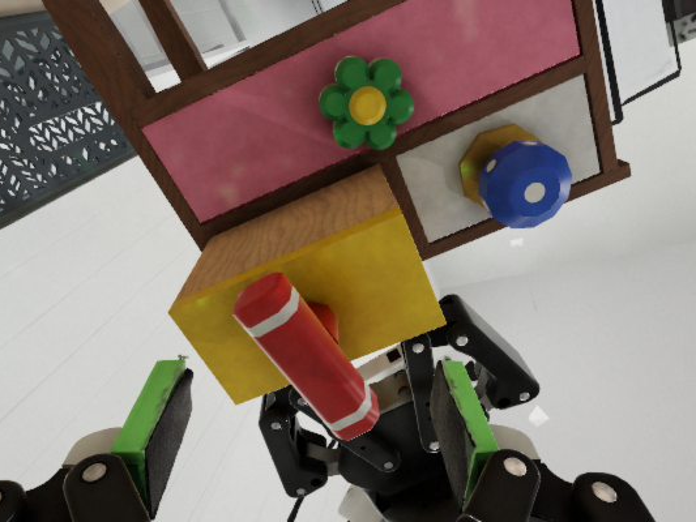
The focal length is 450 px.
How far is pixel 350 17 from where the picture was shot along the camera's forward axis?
0.196m

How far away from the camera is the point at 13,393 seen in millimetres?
1635

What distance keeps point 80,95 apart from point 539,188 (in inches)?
15.10

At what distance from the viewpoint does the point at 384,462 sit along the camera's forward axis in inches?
8.61

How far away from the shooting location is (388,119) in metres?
0.186

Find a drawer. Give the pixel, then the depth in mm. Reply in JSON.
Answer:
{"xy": [444, 197], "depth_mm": 234}

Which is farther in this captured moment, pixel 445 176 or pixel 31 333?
pixel 31 333

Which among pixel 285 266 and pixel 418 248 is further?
pixel 418 248

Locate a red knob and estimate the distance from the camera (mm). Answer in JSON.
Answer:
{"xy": [297, 328], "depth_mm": 139}

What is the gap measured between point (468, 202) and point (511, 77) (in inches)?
2.48

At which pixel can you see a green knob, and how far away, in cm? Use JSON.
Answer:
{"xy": [361, 114], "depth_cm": 18.1}

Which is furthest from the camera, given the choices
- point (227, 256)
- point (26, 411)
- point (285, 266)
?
point (26, 411)

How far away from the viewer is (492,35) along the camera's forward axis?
202 mm

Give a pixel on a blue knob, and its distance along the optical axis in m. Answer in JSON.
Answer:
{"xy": [519, 201], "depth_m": 0.195}

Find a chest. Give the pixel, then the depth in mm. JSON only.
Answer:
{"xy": [105, 71], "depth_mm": 199}

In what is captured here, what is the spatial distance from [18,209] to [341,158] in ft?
0.849

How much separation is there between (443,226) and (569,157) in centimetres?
7.2

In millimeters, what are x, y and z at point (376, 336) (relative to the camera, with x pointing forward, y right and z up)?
(180, 12, -30)

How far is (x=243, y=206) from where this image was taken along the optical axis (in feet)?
0.756

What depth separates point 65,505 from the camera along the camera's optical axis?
0.097 m

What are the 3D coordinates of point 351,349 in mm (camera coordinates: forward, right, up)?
(182, 2, -36)

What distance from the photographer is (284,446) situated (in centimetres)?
21.5
